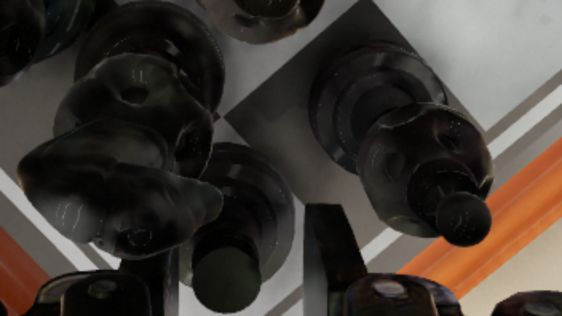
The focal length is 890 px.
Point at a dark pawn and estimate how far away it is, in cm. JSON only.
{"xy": [404, 139], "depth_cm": 13.7}
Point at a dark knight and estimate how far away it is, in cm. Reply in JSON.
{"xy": [126, 104], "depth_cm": 13.1}
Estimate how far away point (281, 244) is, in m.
0.182
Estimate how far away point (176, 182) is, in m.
0.110
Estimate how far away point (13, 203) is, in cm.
19.0
